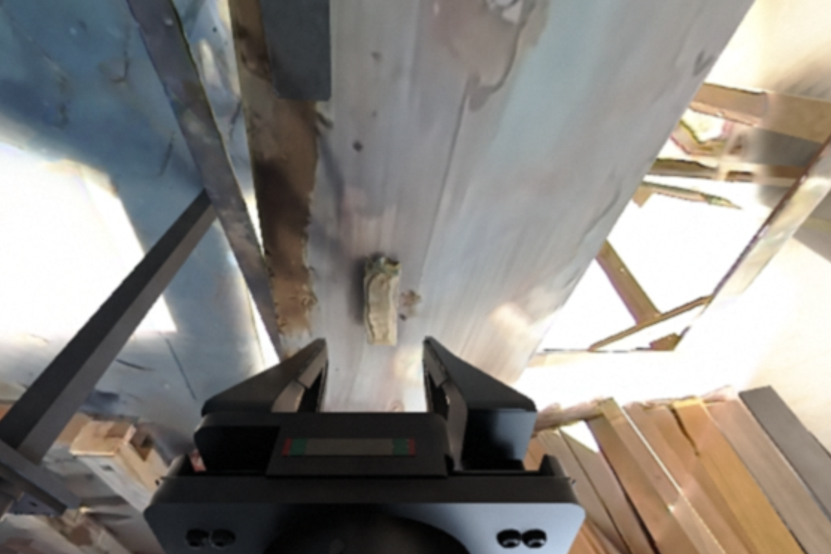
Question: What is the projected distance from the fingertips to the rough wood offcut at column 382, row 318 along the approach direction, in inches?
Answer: 1.1

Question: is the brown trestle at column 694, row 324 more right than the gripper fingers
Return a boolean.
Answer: True

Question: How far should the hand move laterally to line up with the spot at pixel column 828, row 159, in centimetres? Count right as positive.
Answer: 35.6

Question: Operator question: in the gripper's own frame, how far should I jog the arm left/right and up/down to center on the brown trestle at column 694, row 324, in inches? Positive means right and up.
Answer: 14.3, -4.4

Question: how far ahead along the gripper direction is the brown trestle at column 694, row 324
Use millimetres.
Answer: 199

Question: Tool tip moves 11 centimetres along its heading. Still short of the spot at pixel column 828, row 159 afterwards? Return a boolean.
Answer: True

